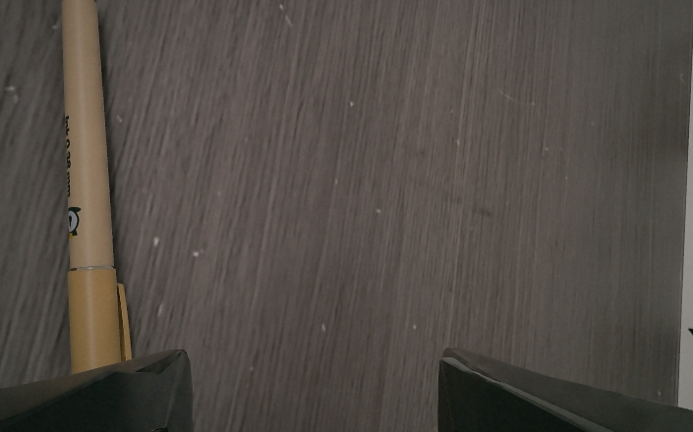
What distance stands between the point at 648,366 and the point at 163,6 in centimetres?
32.9

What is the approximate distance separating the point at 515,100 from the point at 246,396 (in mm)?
201

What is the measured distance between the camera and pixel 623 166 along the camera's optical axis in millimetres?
412

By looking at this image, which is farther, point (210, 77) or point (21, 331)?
point (210, 77)

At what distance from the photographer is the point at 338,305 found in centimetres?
26.7

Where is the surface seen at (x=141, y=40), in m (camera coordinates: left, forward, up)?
(0.066, 0.228, 0.056)

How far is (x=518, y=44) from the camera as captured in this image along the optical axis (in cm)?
35.8

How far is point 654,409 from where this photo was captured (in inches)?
2.40

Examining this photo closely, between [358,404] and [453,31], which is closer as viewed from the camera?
[358,404]

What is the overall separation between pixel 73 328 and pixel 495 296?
0.19 metres

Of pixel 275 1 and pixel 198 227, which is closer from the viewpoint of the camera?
pixel 198 227

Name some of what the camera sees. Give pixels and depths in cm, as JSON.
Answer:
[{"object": "tan pen cap", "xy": [96, 348], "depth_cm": 19.5}]

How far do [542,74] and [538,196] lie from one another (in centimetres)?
6.6

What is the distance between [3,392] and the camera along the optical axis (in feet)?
0.22

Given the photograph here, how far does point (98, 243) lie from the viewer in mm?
199

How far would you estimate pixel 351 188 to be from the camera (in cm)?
27.8

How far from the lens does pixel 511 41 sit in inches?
13.97

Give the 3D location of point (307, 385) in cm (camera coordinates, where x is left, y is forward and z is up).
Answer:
(1.4, 25.4, -6.1)
